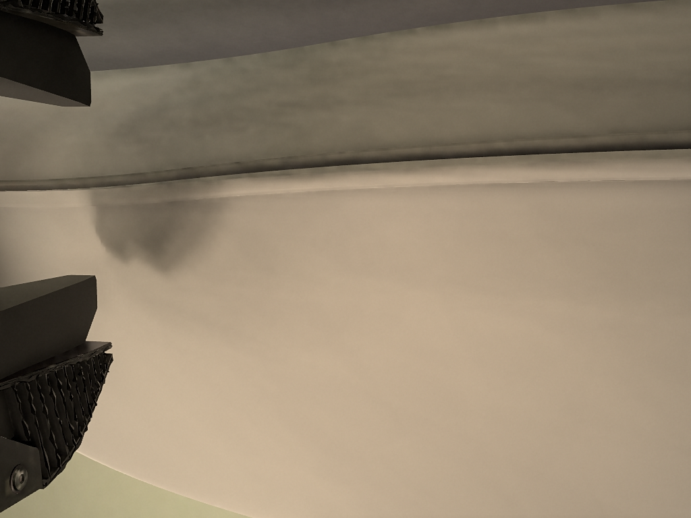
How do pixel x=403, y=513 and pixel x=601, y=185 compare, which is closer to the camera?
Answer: It's pixel x=601, y=185.
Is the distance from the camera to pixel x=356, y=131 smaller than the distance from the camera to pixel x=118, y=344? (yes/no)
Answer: Yes
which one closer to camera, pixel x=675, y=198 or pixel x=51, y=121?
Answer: Pixel x=675, y=198 is in front.
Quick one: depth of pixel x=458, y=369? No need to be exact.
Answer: Close to 16 cm.
